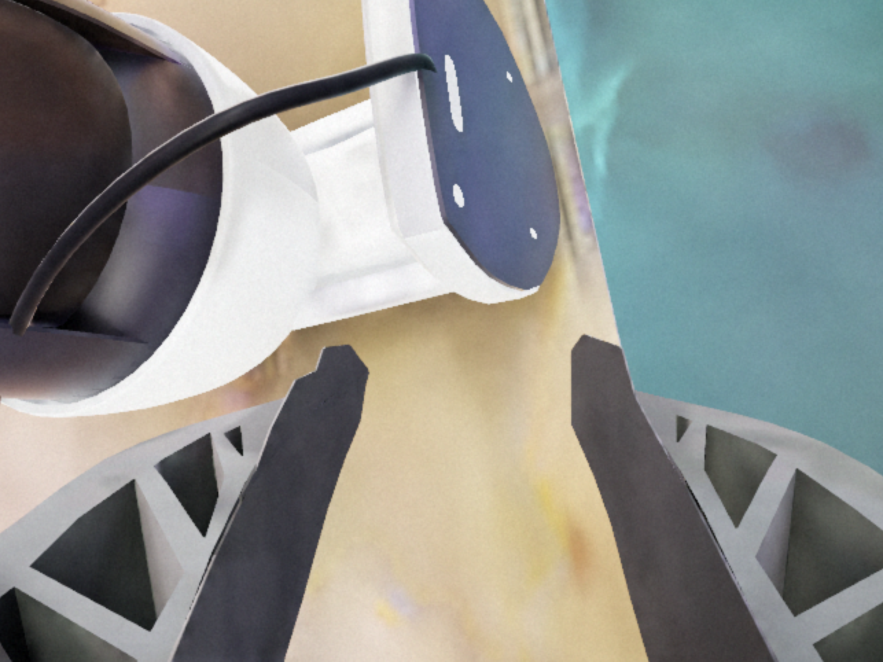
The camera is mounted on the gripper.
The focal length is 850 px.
Q: How far away from the fingertips is the point at column 442, row 348?
A: About 14.2 centimetres.
